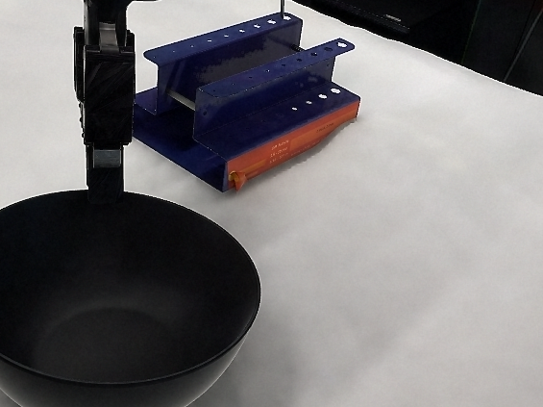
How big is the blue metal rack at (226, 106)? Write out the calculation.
Real span ≈ 20.2 cm
Edges: (134, 137), (331, 80)
Apparent span = sqrt((331 - 134)^2 + (137 - 80)^2) = 205 px
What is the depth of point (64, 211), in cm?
49.9
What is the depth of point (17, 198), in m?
0.596
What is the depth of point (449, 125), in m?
0.806
